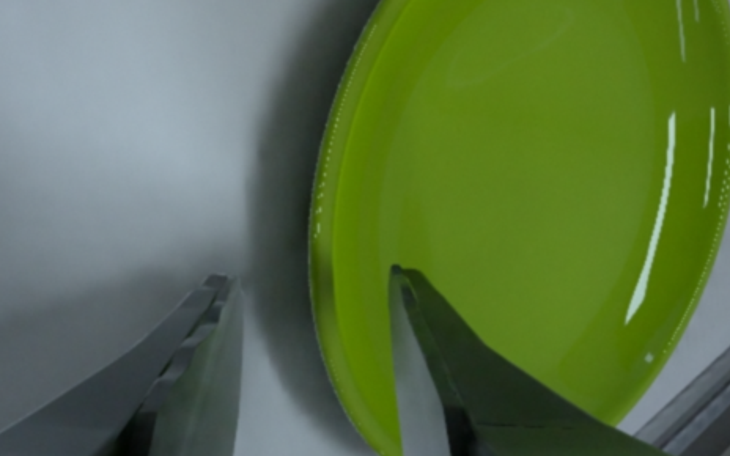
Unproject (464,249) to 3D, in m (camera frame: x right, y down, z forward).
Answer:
(0.024, 0.005, 0.191)

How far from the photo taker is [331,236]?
0.494 ft

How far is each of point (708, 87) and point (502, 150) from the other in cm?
7.6

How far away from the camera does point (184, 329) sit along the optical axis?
10.9 centimetres

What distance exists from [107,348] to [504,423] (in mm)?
92

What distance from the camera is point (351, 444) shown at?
0.19 meters

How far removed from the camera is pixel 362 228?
6.65 inches

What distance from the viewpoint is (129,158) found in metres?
0.14

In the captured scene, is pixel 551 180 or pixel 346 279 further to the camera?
pixel 551 180

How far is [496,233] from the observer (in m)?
0.20

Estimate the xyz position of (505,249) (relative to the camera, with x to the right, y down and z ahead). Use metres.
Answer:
(0.035, 0.005, 0.200)

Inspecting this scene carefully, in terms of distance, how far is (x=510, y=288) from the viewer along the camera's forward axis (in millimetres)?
205

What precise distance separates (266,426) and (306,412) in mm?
10

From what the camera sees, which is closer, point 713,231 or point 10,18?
point 10,18

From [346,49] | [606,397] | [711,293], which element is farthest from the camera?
[711,293]

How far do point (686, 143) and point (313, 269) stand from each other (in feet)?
0.45

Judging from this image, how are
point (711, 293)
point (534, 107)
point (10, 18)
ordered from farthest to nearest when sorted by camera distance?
point (711, 293) → point (534, 107) → point (10, 18)

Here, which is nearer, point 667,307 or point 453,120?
point 453,120

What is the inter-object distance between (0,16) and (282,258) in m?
0.07

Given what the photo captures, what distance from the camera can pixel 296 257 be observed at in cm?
16.9

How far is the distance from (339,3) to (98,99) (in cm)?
5.3

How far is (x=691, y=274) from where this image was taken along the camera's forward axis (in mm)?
239

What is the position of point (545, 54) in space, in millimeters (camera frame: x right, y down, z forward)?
(44, -42, 193)
